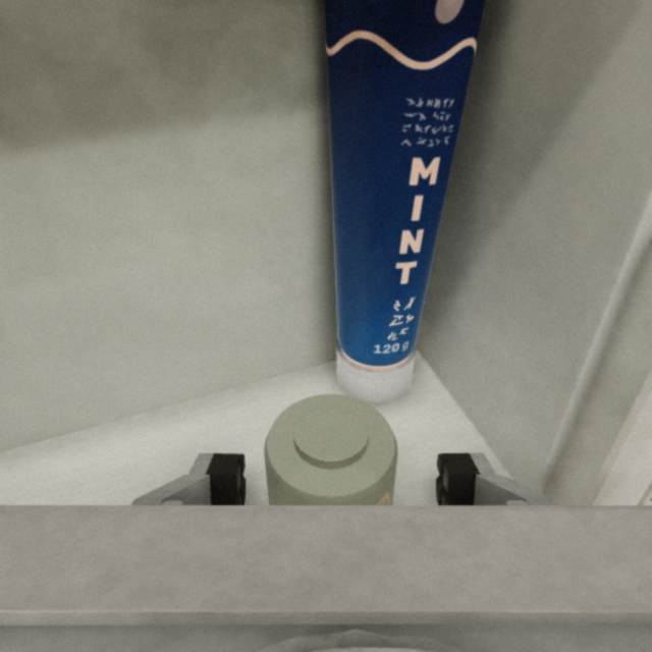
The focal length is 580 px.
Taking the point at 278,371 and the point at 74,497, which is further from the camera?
the point at 278,371

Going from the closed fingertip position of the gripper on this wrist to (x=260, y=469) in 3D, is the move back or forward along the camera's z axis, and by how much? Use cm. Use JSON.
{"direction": "forward", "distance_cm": 2.9}

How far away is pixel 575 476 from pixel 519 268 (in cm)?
7.2

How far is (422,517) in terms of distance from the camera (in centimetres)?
13.6

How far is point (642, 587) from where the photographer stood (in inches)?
4.45

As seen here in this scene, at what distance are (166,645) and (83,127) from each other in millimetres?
140

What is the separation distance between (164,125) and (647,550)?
16.9 cm

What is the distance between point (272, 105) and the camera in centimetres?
18.7

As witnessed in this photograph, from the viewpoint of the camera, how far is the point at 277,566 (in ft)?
0.390

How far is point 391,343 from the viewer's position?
0.747 feet

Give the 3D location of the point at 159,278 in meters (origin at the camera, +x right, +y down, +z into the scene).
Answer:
(-0.060, -0.017, 0.211)

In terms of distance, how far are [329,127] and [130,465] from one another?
146mm

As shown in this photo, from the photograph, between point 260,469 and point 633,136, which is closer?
point 633,136

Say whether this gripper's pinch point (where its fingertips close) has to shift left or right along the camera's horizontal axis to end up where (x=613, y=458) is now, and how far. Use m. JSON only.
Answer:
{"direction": "right", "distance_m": 0.082}

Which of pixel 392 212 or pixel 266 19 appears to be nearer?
pixel 266 19

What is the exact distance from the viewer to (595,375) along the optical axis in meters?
0.173

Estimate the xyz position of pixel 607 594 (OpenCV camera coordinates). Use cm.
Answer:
(5.4, 5.1, 11.1)

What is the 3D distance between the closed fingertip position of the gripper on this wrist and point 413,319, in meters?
0.065

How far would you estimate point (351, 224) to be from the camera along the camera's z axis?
20.3cm

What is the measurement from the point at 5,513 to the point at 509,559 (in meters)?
0.115

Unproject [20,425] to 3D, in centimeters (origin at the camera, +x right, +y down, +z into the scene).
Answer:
(-11.9, 3.9, 22.9)

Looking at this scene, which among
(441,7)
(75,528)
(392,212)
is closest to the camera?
(75,528)

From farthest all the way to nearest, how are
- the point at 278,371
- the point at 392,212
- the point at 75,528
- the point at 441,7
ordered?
the point at 278,371 > the point at 392,212 > the point at 441,7 > the point at 75,528

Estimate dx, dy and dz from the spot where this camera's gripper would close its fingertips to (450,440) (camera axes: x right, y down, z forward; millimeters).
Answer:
(45, -2, 39)

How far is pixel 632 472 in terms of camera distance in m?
0.188

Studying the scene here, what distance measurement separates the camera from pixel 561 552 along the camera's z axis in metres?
0.123

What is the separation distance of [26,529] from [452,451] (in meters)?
0.154
